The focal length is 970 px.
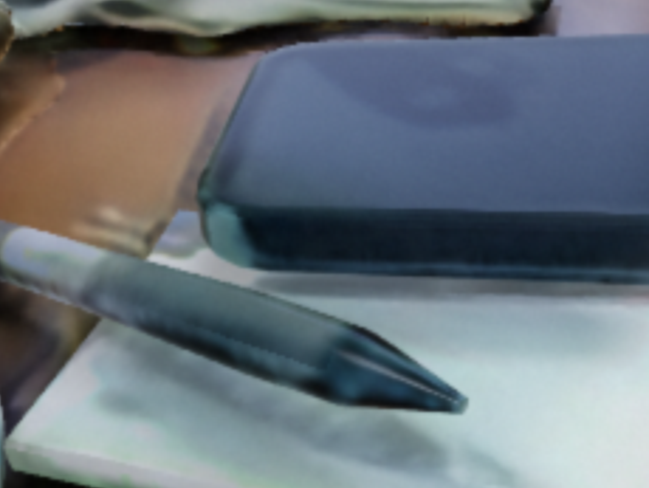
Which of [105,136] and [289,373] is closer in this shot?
[289,373]

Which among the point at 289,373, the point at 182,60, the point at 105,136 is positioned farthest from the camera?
the point at 182,60

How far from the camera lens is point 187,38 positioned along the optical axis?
256 millimetres

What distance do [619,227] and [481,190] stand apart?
0.84 inches

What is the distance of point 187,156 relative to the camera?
205mm

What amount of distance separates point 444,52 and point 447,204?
0.067 m

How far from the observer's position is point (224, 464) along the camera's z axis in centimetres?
12.5

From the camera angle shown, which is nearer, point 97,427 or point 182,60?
point 97,427

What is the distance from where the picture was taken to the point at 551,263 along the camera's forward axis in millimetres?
147

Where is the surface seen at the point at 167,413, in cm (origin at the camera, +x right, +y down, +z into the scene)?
(-2.2, 2.4, 13.4)

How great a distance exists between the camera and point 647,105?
0.577 feet

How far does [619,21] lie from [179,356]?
5.93 inches

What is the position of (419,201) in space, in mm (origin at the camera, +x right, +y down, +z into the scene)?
(14, -6, 151)

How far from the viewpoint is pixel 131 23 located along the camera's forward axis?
9.76 inches

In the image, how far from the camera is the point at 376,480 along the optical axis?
121 millimetres

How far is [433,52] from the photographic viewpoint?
208 millimetres

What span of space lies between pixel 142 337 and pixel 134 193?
54mm
